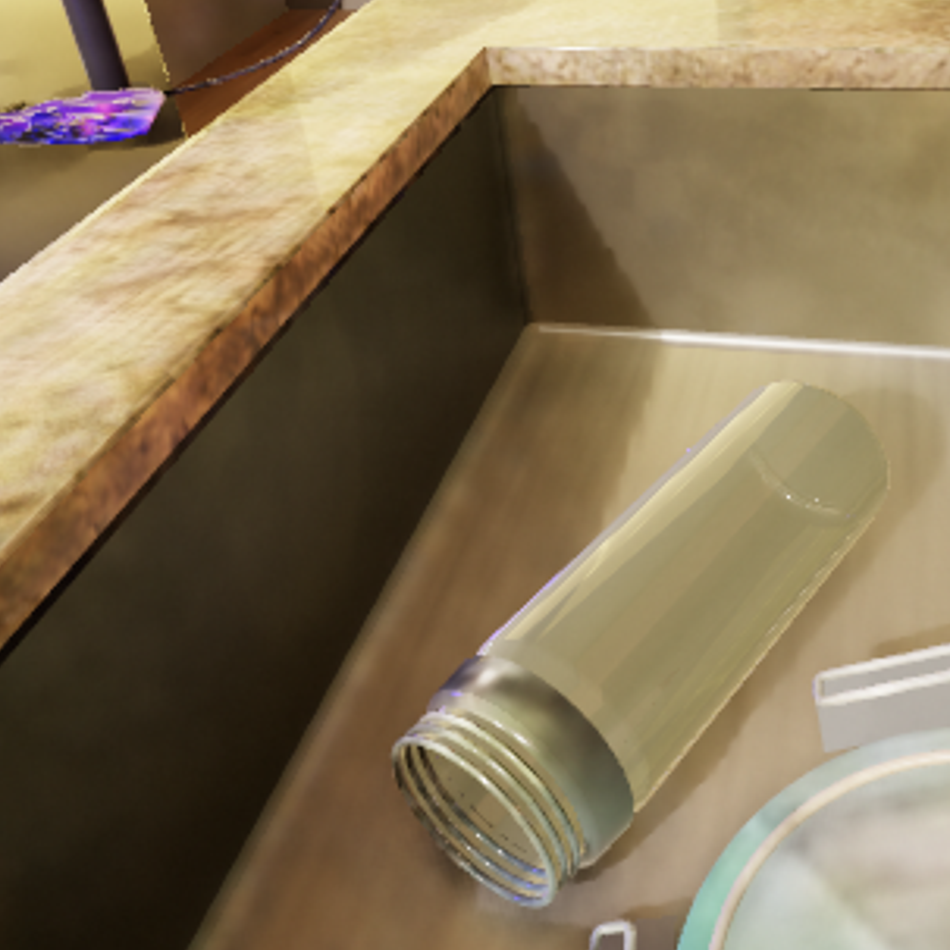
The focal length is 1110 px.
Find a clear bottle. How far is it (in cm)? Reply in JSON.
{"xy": [656, 600], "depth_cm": 33.9}
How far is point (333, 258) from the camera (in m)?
0.378
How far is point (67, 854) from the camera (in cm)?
26.7
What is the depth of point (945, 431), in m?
0.501
